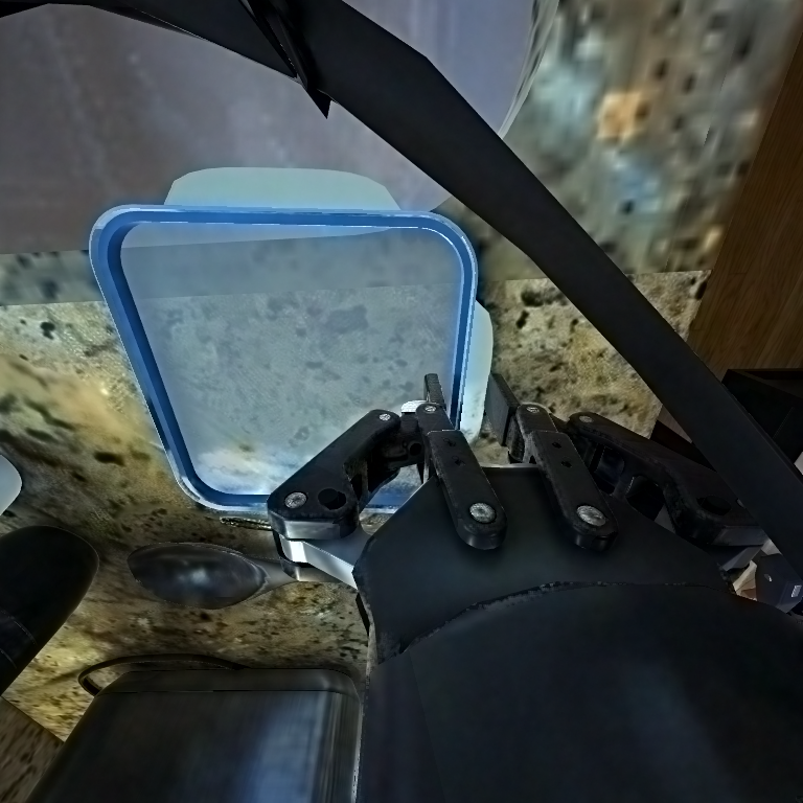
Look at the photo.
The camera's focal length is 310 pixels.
| depth of the point at x=203, y=85 (millimeters) | 297 |
| the point at x=203, y=85 offset from gripper (L/R) (millimeters; count right as positive) | -223 |
| required lateral move for the point at x=496, y=99 | right |
| sideways offset of the point at x=28, y=209 from fingertips (millimeters; count right as positive) | -335 |
